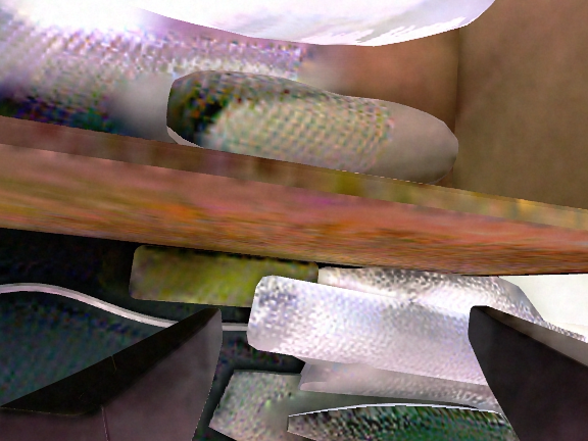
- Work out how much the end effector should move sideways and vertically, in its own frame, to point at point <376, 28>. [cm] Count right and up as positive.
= [+1.4, +9.0]
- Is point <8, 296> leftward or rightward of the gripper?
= left
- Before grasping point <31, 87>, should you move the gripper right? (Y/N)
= N
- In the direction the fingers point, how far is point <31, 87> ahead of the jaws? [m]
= 0.047
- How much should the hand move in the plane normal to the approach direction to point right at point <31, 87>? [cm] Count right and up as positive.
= [-11.1, +6.9]
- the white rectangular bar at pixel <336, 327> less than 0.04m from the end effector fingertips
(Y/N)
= Y
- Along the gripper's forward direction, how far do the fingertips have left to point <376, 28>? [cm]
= 5.0
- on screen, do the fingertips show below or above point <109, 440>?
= above
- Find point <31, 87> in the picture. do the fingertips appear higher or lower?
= lower
